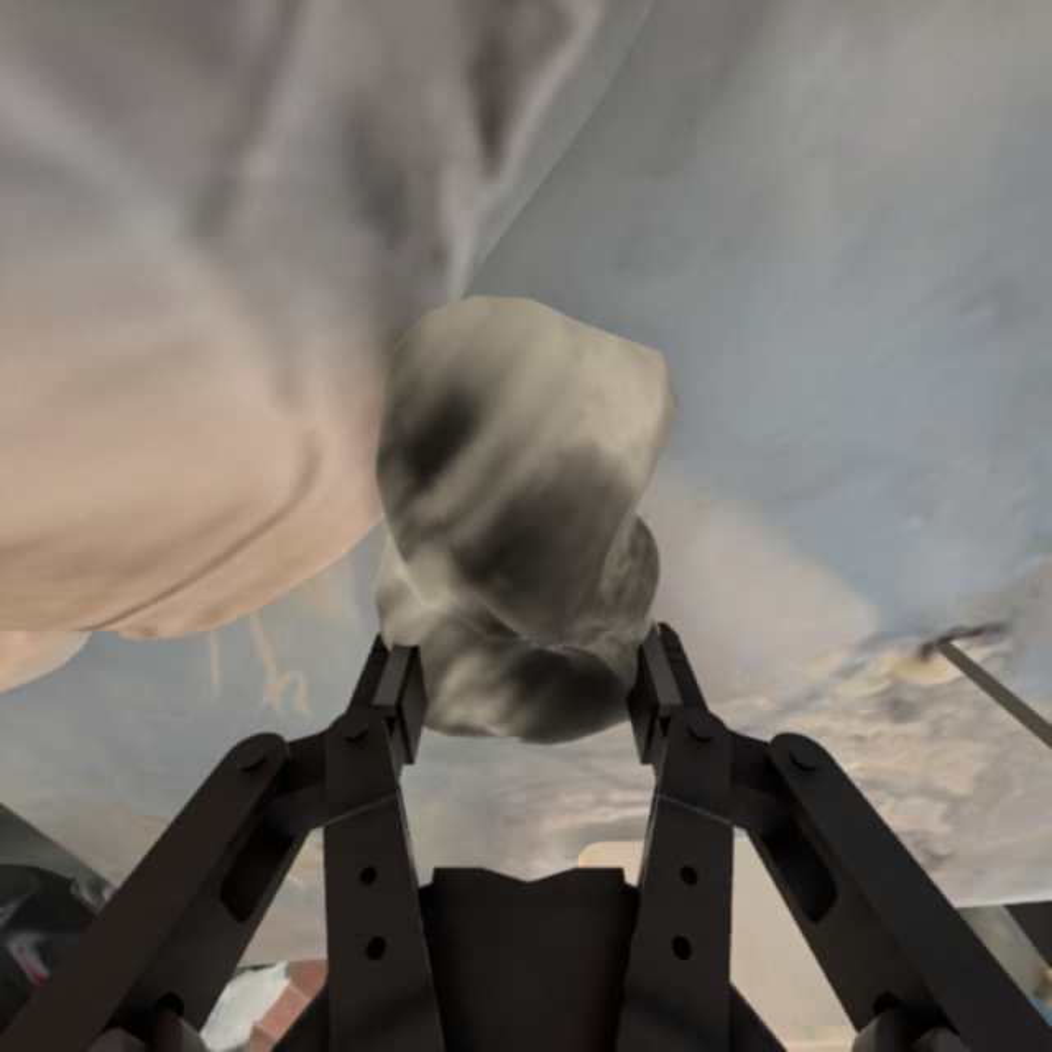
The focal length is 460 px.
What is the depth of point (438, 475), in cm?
8.0
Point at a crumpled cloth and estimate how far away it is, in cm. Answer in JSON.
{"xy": [554, 487], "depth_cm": 8.2}
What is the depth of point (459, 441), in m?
0.077
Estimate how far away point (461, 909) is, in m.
0.070
